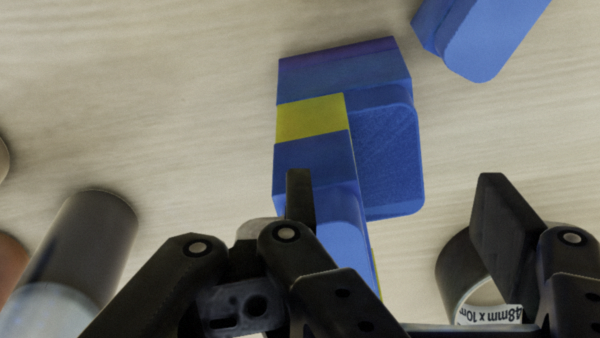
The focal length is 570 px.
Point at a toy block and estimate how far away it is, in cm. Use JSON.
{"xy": [290, 60], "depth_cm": 29.9}
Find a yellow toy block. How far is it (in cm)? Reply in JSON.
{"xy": [295, 118], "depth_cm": 24.5}
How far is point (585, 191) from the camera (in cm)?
36.3
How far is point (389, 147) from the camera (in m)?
0.252
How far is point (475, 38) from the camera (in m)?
0.244
